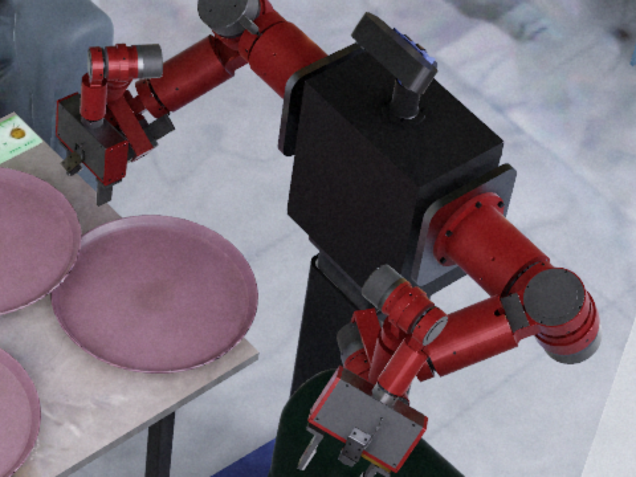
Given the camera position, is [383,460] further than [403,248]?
No

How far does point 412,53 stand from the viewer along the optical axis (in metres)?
3.133

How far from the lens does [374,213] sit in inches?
130.92

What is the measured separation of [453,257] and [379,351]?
0.334m

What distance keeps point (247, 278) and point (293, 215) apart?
140 millimetres

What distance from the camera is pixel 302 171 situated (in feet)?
11.312

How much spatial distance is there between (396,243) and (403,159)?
155mm

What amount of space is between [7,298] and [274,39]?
62.5 cm

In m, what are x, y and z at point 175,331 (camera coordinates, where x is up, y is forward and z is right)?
(-0.157, 3.483, -0.240)

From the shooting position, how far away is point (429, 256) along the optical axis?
3275 millimetres

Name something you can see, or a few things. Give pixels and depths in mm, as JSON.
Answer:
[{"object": "purple round tray", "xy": [24, 243], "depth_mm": 3560}]

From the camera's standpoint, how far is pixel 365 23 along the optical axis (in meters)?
3.169

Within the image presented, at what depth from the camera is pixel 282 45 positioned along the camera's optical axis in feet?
11.359

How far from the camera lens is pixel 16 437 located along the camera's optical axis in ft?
10.840

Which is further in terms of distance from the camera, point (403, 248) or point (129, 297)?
point (129, 297)

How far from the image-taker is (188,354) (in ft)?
11.332

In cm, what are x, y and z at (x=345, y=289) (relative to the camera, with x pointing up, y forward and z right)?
(-8.7, 353.7, 4.6)

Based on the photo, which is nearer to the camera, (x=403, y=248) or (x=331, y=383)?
(x=331, y=383)
